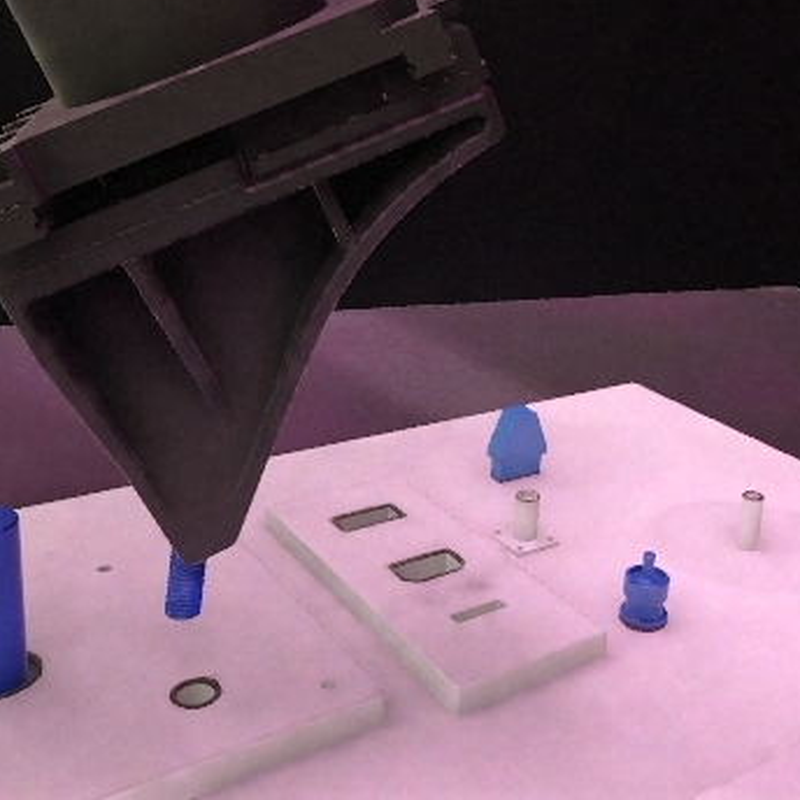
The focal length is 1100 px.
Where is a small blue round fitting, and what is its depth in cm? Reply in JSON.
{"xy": [652, 589], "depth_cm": 31.9}
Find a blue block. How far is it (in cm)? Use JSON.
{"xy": [515, 447], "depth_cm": 40.9}
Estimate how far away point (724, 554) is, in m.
0.372
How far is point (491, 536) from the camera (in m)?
0.370
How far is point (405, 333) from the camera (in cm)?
59.9
